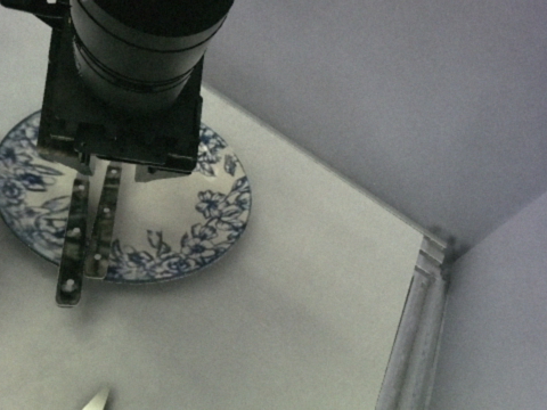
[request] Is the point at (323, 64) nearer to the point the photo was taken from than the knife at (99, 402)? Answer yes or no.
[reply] no
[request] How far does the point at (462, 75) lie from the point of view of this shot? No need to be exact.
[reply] 0.41 m
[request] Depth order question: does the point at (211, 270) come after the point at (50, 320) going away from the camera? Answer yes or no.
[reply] yes
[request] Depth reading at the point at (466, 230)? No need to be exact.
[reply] 0.51 m
